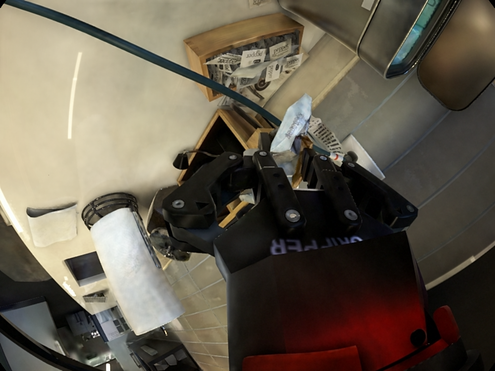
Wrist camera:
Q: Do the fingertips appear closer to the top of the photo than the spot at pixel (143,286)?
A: Yes.
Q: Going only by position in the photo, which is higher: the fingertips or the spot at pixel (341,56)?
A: In the photo, the spot at pixel (341,56) appears higher than the fingertips.
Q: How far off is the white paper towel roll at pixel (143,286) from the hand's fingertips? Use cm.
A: The gap from the gripper tips to the white paper towel roll at pixel (143,286) is around 39.8 cm.
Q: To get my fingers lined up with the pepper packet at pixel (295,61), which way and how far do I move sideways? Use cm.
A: The lateral offset of the pepper packet at pixel (295,61) from the gripper fingertips is 5.4 cm to the right.
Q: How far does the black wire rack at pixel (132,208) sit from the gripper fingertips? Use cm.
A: Distance from the claw tips to the black wire rack at pixel (132,208) is estimated at 43.4 cm.
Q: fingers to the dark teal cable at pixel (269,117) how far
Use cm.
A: Distance from the fingertips to the dark teal cable at pixel (269,117): 7.7 cm.
